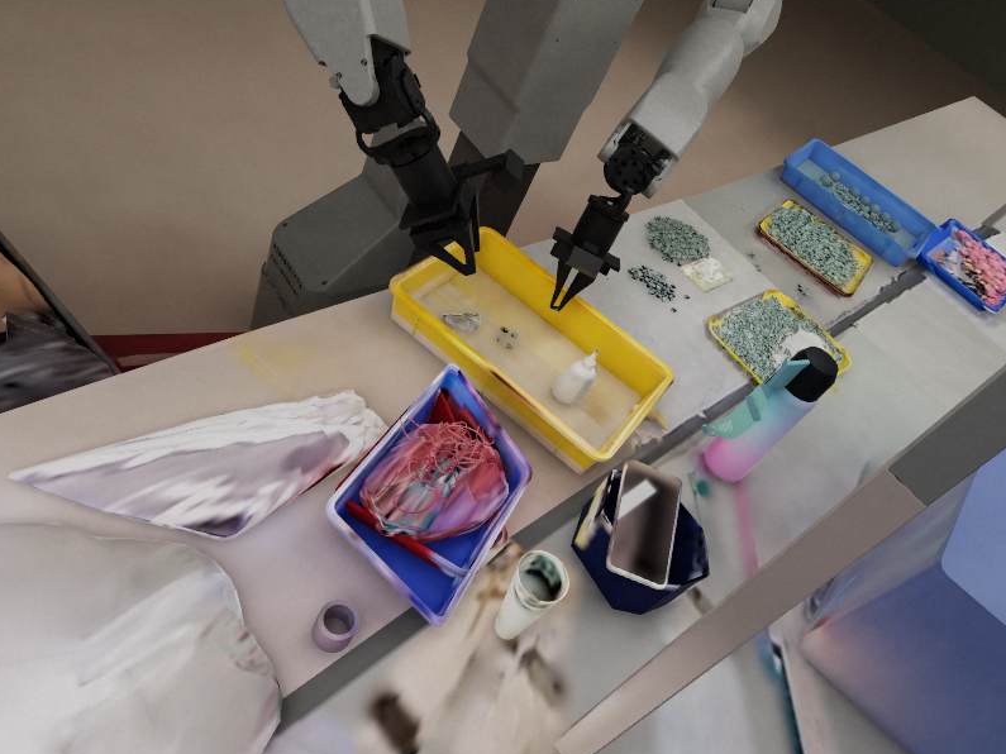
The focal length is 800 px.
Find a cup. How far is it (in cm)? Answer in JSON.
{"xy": [539, 573], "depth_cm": 84.6}
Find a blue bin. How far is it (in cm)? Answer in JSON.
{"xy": [978, 263], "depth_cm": 199.7}
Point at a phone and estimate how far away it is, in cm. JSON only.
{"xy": [638, 495], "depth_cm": 95.9}
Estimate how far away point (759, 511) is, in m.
1.139
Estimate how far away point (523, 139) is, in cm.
136.7
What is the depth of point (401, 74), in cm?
79.0
